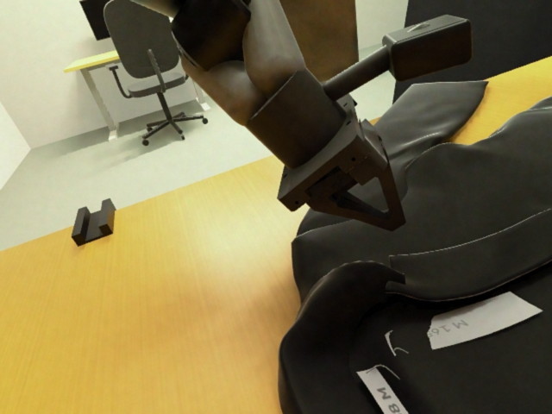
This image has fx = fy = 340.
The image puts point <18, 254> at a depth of 48 centimeters.
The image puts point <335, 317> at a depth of 24 centimeters.
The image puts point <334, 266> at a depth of 31 centimeters.
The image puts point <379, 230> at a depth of 34 centimeters.
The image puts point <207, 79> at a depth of 23 centimeters.
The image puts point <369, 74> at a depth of 21 centimeters.
